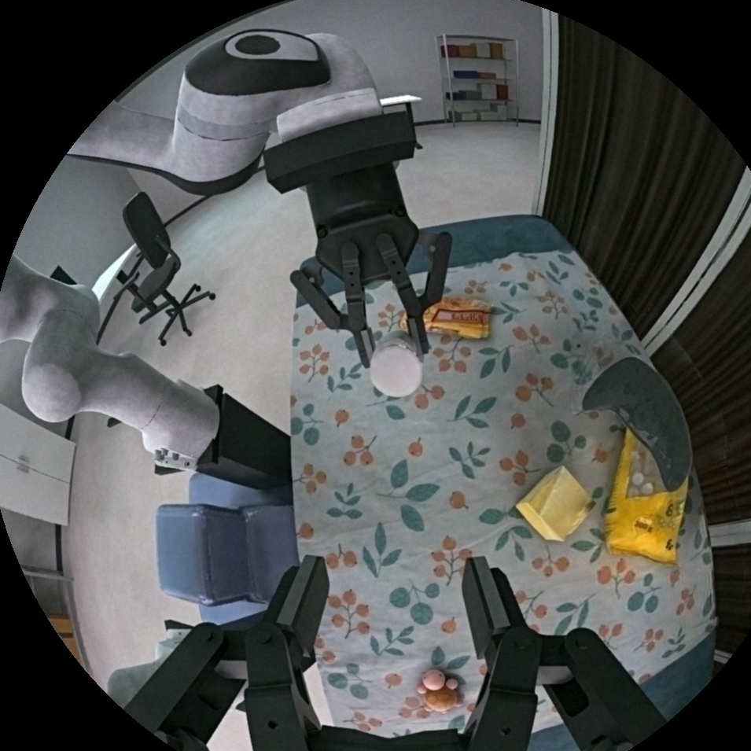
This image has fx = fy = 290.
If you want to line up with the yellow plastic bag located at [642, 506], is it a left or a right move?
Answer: right
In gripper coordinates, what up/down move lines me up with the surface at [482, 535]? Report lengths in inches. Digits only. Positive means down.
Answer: 6.6
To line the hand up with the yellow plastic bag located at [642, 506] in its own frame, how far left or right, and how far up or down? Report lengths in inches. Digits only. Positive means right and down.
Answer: 13.6, 4.6
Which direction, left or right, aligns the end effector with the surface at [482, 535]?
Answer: right
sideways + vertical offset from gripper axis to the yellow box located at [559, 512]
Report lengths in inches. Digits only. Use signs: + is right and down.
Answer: 7.6, 4.1
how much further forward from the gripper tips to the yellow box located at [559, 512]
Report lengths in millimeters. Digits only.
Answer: 176
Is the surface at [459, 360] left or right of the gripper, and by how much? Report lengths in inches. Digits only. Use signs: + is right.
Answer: 3.9
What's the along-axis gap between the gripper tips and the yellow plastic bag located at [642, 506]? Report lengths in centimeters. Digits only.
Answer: 16.8
